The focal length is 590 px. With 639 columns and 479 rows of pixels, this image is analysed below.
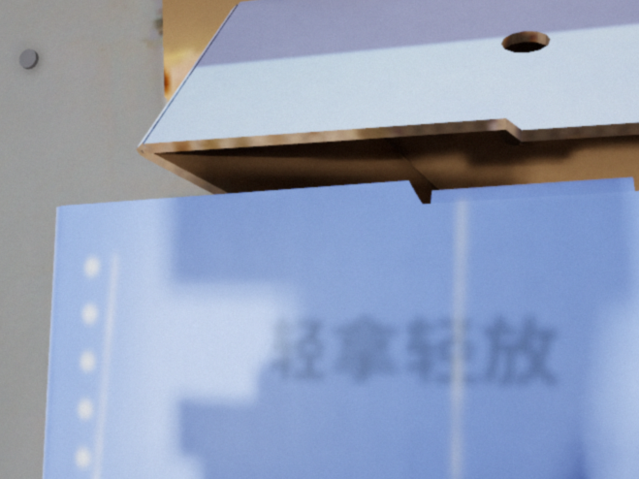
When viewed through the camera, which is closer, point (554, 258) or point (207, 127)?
point (554, 258)

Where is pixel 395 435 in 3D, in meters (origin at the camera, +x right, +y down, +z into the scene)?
(0.015, 0.038, 0.112)

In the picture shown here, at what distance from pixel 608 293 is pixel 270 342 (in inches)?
2.63

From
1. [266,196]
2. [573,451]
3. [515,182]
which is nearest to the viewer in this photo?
[573,451]

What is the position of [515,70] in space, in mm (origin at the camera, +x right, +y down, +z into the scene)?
(46, -40, 139)

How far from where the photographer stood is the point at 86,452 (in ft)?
0.444

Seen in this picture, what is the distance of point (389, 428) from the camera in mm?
112

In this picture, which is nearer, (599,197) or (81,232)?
(599,197)

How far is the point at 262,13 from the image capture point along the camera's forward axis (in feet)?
0.651

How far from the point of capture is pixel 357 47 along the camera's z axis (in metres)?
0.166

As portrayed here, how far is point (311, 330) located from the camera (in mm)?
121

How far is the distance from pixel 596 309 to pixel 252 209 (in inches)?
2.85

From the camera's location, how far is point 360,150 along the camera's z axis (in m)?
0.197

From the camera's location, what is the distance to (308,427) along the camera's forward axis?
0.387ft

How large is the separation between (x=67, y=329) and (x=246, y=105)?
2.72 inches

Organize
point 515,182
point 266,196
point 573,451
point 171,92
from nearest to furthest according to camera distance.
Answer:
point 573,451 → point 266,196 → point 515,182 → point 171,92

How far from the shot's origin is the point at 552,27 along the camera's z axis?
0.152 metres

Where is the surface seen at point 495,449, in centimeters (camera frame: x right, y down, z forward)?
(3.2, 3.9, 10.5)

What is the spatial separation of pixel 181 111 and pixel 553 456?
11.9cm

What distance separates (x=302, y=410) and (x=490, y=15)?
0.118 m

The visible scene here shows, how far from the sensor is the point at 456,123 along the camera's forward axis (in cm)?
12.8

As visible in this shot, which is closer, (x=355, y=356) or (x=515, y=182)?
(x=355, y=356)

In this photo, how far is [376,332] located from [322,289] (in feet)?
0.048
